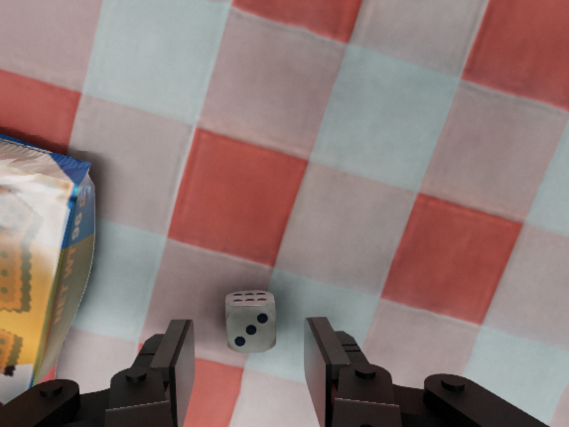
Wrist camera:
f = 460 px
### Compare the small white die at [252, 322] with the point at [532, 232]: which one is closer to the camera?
the small white die at [252, 322]

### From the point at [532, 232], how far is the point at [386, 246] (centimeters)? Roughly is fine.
approximately 5 cm

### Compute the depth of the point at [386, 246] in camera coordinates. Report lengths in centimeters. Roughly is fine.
approximately 17 cm

